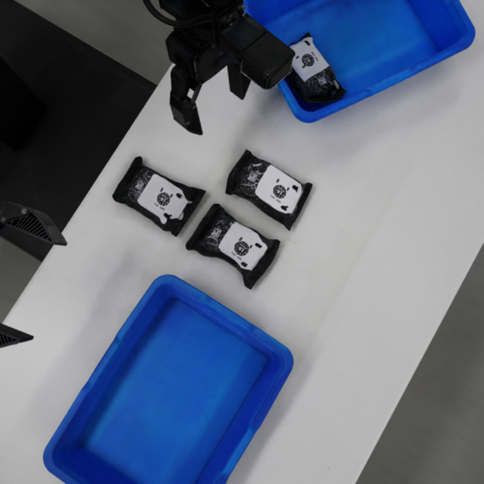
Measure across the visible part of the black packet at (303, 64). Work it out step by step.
True span ≈ 11.5 cm
Edge pixels: (290, 43), (327, 102)
Apparent span = sqrt((327 - 290)^2 + (102 - 43)^2) = 70 px
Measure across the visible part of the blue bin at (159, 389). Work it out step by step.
True span ≈ 24.2 cm
Edge pixels: (97, 364), (242, 454)
Apparent span = sqrt((242 - 97)^2 + (454 - 364)^2) = 171 px
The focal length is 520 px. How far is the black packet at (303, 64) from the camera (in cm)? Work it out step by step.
Distance = focal length * true span / apparent span = 520 * 11.5 / 70 = 85.4 cm
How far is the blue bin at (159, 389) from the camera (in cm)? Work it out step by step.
Distance = focal length * true span / apparent span = 520 * 24.2 / 171 = 73.6 cm
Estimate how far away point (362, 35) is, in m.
0.886
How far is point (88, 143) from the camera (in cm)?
136.3
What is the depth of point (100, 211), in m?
0.840
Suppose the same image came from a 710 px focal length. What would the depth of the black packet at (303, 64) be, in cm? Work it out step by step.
Distance = focal length * true span / apparent span = 710 * 11.5 / 70 = 116.6 cm
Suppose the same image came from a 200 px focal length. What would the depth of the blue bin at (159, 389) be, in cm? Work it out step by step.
Distance = focal length * true span / apparent span = 200 * 24.2 / 171 = 28.3 cm
